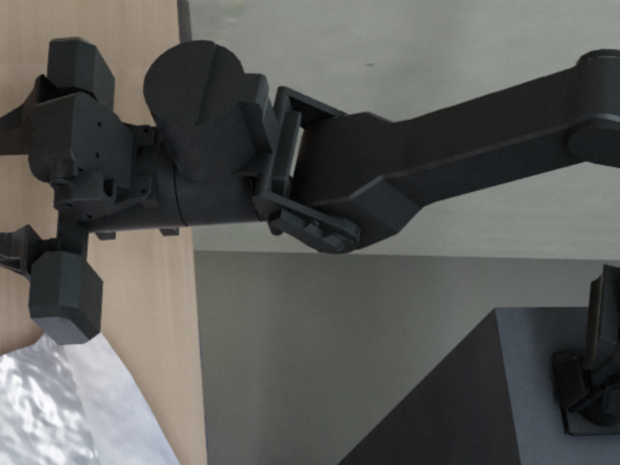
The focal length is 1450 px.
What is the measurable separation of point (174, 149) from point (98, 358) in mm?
211

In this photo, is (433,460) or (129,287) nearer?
(129,287)

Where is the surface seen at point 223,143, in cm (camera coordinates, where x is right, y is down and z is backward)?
(-4.8, -5.0, -80.7)

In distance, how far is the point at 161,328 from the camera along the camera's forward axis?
3.311ft

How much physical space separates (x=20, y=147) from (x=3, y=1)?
0.653ft

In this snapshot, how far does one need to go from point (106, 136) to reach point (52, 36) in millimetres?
263

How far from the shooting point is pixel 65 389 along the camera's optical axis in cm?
95.1

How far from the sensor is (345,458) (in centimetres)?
144.2

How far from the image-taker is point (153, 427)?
0.96 meters

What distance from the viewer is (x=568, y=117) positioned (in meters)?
0.74

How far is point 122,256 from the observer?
1.02 m

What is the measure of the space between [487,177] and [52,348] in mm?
329

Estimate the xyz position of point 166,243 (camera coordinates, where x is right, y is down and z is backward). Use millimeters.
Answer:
(-102, 8, -1037)

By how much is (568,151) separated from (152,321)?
36.6cm

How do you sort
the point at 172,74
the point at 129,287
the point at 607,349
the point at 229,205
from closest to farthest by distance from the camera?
the point at 172,74, the point at 229,205, the point at 607,349, the point at 129,287

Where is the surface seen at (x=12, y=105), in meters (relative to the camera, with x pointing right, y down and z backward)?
(-0.215, -0.092, -1.051)

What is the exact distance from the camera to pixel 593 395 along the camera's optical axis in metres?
1.02

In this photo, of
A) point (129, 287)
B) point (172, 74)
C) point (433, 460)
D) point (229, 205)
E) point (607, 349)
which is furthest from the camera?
point (433, 460)

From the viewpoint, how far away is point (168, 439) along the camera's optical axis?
978 mm

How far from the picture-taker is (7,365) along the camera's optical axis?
94.1 centimetres

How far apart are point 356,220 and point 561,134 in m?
0.15

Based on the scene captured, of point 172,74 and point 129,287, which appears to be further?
point 129,287
